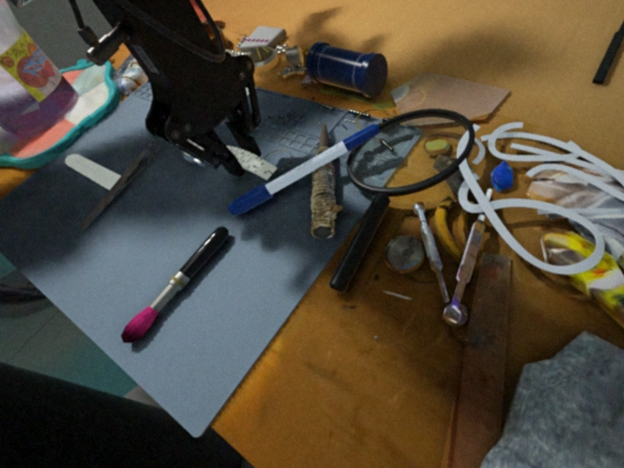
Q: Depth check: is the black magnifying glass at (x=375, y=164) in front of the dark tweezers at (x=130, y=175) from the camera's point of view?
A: Yes
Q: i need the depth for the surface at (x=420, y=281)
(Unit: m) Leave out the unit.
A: 0.241
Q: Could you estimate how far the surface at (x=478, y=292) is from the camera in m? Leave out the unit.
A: 0.221
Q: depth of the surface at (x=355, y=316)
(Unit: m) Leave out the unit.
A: 0.241
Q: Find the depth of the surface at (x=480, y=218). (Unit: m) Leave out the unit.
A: 0.238
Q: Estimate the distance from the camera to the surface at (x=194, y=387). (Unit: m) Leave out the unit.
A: 0.247
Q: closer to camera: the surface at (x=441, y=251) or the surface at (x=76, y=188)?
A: surface at (x=441, y=251)
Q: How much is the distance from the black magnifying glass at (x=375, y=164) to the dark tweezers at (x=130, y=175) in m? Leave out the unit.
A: 0.245
